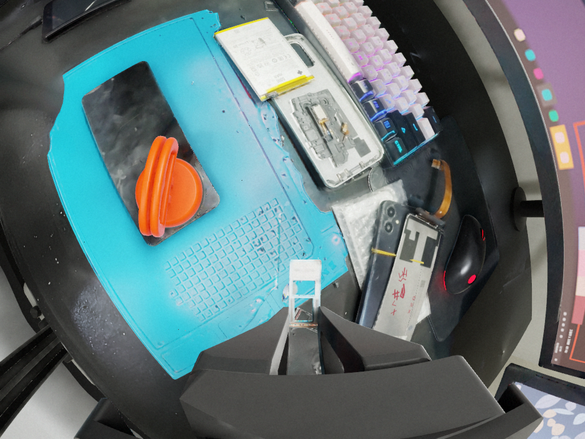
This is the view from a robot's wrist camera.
The gap between the jaw tips and the bubble wrap bag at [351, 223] is about 14.6 centimeters.
The TCP, moving up or down in the tool frame to center on the orange suction cup, needs to go 5.3 centimeters up.
Looking down the gripper's axis, the fingertips are behind the orange suction cup by 4.2 centimeters.
The black computer mouse at [468, 267] sits 28.2 centimeters from the gripper's fingertips.
Laterally, the white phone battery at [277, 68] lies away from the gripper tips by 2.0 centimeters left.
The white phone battery sits 22.3 centimeters from the camera.
